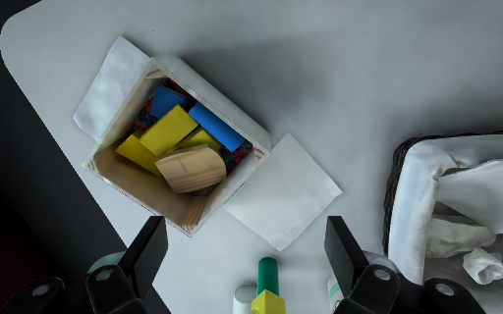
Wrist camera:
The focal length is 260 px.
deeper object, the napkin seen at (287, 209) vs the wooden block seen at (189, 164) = The napkin.
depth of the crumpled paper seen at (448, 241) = 29.3 cm.
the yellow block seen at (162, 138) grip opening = 3.0 cm.
